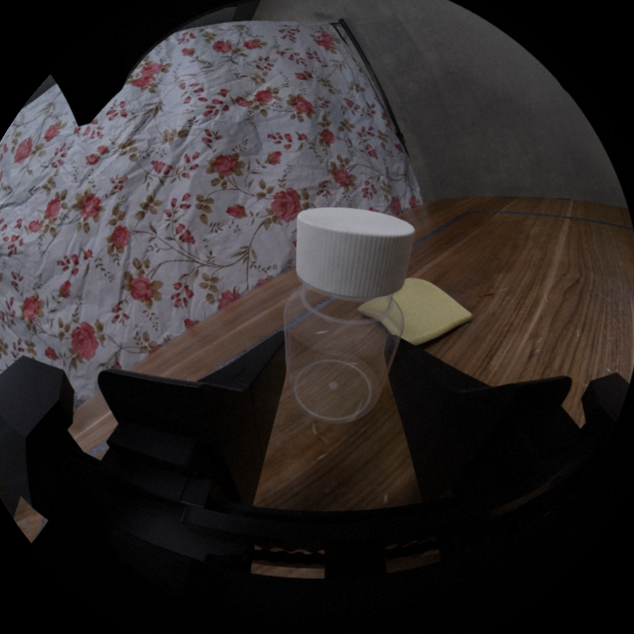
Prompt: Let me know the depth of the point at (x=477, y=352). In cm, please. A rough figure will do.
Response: 17

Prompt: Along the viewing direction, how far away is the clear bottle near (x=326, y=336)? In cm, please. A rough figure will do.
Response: 7

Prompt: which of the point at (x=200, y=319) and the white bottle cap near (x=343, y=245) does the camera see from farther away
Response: point at (x=200, y=319)

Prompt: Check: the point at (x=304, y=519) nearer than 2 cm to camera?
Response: No.

